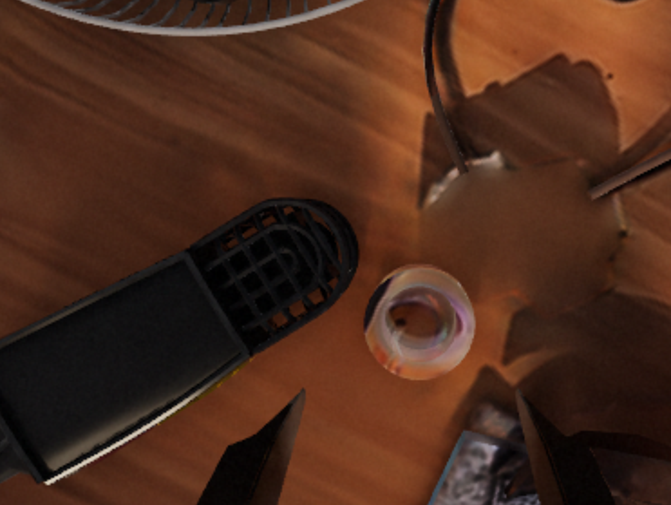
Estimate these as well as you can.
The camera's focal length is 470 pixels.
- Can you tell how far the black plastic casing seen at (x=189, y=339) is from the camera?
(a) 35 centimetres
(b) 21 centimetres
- b
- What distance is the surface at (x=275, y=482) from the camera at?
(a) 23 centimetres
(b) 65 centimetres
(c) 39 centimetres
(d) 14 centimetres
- d
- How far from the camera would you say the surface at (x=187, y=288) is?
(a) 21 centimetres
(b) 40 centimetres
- a
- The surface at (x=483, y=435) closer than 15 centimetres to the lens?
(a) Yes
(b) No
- b
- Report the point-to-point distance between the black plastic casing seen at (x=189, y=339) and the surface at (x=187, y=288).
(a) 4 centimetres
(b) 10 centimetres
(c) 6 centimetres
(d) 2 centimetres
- d
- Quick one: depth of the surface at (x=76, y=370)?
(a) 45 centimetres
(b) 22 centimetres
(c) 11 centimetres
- b
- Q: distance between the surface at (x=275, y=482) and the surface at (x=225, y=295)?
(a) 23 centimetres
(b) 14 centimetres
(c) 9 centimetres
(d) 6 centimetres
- c
